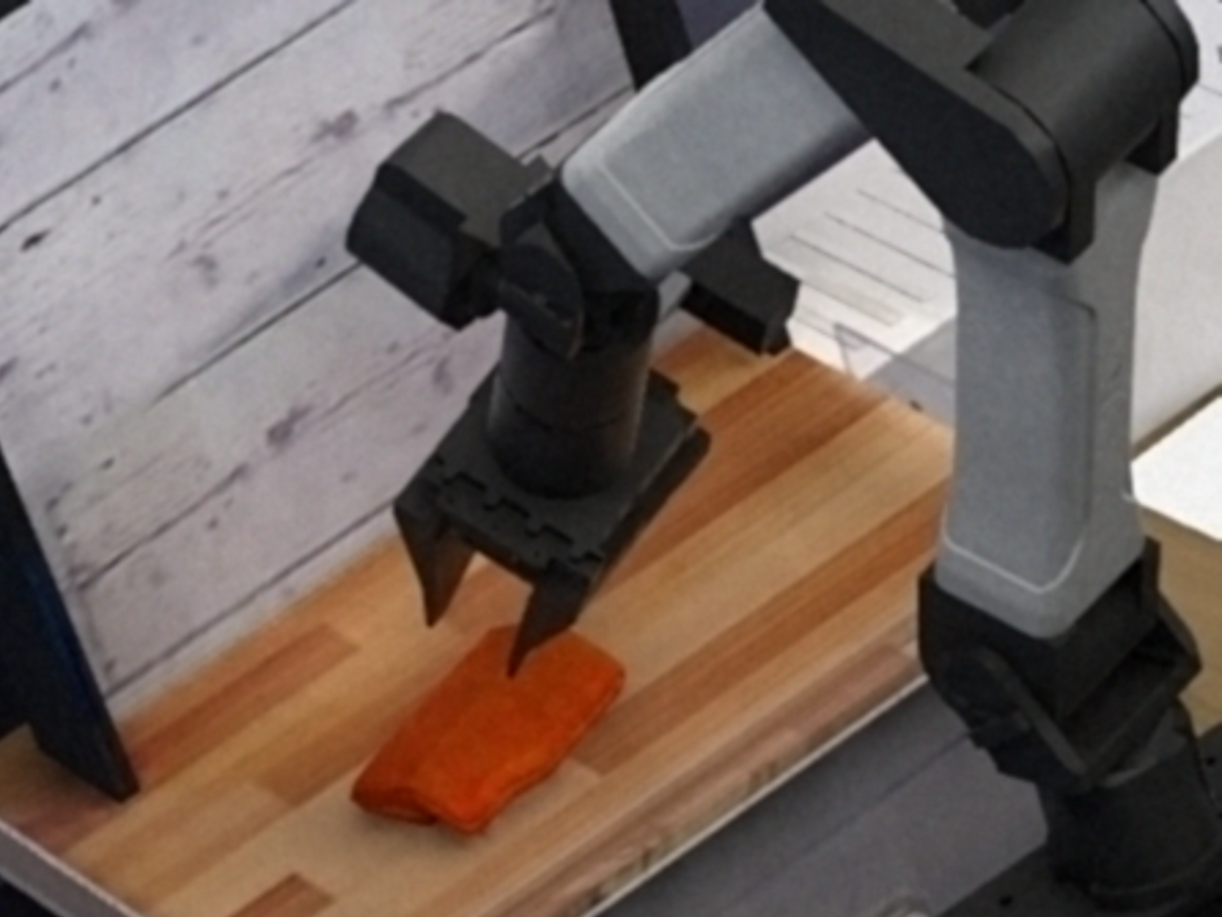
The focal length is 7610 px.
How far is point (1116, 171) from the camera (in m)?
2.64
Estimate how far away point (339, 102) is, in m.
3.10
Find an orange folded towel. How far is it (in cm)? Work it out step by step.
Location: (473, 753)
Endpoints: (407, 823), (582, 635)
Span in pixels = √((582 - 407)² + (823 - 635)²) = 257 px
True span ≈ 10.8 cm
Depth = focal length · true span / span in pixels = 7610 · 10.8 / 257 = 319.8 cm
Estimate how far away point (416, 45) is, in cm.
311.7
